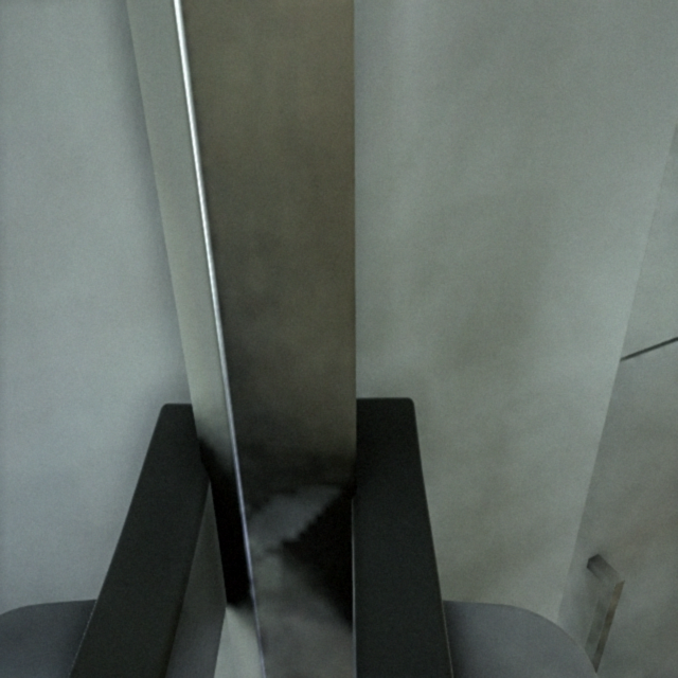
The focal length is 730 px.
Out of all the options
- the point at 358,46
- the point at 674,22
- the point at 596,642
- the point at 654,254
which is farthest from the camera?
the point at 596,642

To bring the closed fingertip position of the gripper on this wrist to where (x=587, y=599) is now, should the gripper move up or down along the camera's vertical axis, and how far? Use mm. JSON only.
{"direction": "down", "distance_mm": 232}

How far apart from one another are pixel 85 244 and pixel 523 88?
5.9 cm

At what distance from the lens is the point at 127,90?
0.073m

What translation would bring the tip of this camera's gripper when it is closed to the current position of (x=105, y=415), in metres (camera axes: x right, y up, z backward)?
(-0.023, 0.006, -0.001)

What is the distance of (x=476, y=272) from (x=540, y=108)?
2.5 cm

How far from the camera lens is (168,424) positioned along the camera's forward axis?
0.260 ft

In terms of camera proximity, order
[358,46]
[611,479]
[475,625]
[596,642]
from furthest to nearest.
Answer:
1. [596,642]
2. [611,479]
3. [358,46]
4. [475,625]

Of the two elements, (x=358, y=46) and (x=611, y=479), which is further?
(x=611, y=479)

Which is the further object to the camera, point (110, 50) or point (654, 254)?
point (654, 254)

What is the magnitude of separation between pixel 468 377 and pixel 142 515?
0.067 metres

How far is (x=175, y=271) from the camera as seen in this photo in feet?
0.198

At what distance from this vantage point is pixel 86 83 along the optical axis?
71 mm

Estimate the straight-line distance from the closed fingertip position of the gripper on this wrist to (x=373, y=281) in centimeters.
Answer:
2.8

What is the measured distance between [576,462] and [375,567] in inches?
3.91

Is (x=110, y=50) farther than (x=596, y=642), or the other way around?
(x=596, y=642)

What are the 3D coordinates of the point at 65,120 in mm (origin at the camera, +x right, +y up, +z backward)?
(-27, 21, -72)

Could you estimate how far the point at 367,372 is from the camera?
0.357ft

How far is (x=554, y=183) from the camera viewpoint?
108 millimetres

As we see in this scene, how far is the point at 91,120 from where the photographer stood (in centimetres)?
7.3

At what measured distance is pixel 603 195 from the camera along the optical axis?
0.114m

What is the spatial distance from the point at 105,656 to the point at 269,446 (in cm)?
2.0

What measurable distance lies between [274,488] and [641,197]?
8.5 centimetres

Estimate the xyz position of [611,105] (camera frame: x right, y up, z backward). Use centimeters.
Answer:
(3.9, 3.4, -10.6)

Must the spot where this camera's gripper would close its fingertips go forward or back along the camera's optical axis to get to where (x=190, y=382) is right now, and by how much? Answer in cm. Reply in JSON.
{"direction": "back", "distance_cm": 2.1}

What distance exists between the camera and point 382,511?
0.068m

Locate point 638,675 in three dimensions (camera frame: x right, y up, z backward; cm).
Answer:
(35.5, -39.9, -86.9)
